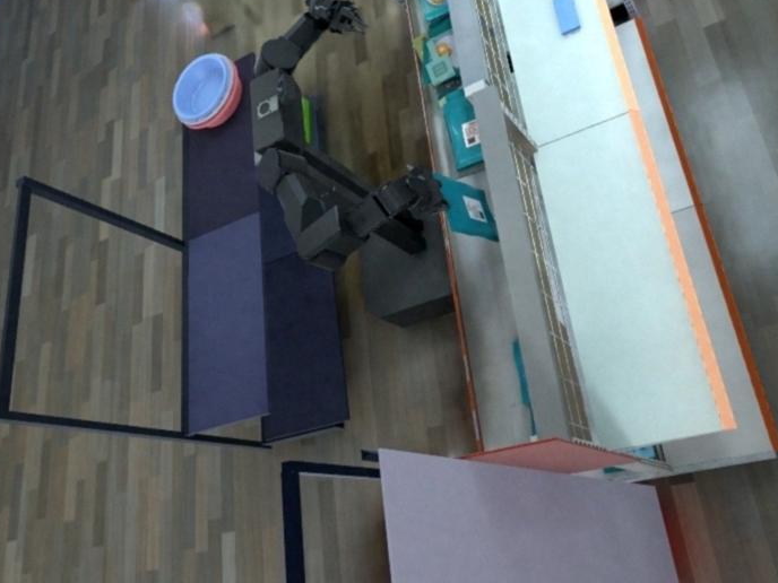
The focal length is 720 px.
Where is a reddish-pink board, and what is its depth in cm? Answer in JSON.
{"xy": [549, 451], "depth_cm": 134.2}
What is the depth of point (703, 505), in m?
2.470
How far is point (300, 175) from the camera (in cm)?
203.9
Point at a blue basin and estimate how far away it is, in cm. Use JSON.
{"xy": [223, 66], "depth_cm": 337.6}
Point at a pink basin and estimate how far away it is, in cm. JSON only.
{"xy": [222, 114], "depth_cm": 340.0}
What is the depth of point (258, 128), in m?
2.137
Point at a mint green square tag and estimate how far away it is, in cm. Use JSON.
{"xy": [435, 69], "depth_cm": 234.6}
